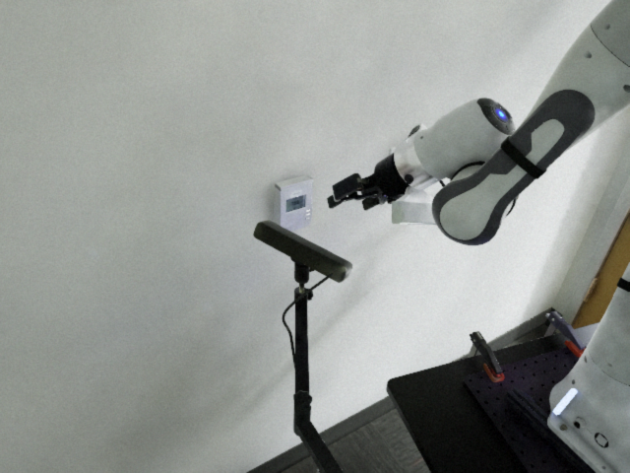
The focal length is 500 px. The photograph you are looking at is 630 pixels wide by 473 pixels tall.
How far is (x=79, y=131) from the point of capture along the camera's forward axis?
757 mm

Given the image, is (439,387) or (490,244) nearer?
(439,387)

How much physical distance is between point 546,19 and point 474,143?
27.35 inches

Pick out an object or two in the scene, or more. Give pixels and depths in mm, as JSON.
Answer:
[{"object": "thermostat", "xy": [290, 202], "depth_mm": 1039}]

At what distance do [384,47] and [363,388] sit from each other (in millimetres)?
1139

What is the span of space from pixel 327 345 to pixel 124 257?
27.60 inches

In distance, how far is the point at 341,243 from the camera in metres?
1.23

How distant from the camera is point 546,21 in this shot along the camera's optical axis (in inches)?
47.47

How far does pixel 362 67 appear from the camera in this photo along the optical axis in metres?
0.98

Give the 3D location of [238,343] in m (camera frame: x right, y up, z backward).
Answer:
(-0.186, -0.260, -1.218)

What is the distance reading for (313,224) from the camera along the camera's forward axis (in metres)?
1.14

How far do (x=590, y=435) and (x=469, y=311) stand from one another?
103.1 cm

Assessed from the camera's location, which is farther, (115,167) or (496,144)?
(115,167)

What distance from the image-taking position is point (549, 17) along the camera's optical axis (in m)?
1.20

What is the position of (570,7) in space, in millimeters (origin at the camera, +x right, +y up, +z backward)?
(627, 562, -1226)

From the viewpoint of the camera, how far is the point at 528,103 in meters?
1.34

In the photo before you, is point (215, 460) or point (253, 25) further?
point (215, 460)

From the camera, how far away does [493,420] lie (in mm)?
881
